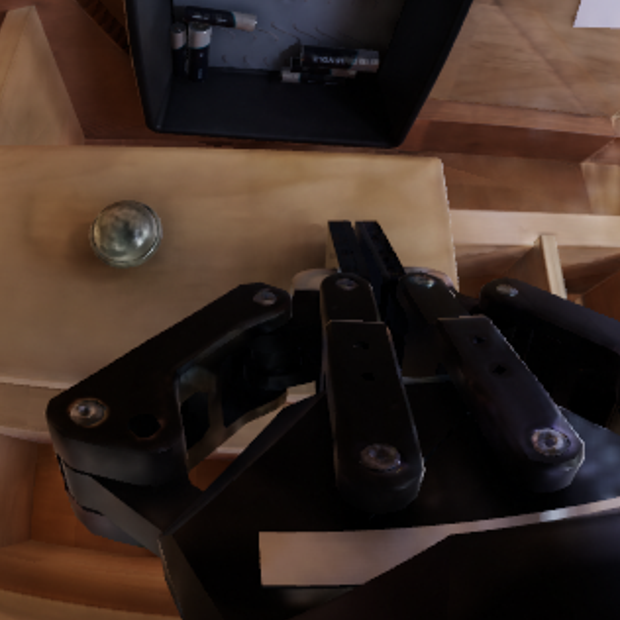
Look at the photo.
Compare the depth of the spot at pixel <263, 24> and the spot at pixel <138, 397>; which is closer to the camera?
The spot at pixel <138, 397>.

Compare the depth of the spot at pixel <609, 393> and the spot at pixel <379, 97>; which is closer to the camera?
The spot at pixel <609, 393>.

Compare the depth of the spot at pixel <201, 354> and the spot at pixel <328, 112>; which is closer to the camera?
The spot at pixel <201, 354>.

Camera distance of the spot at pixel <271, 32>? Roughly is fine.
Roughly 32cm.

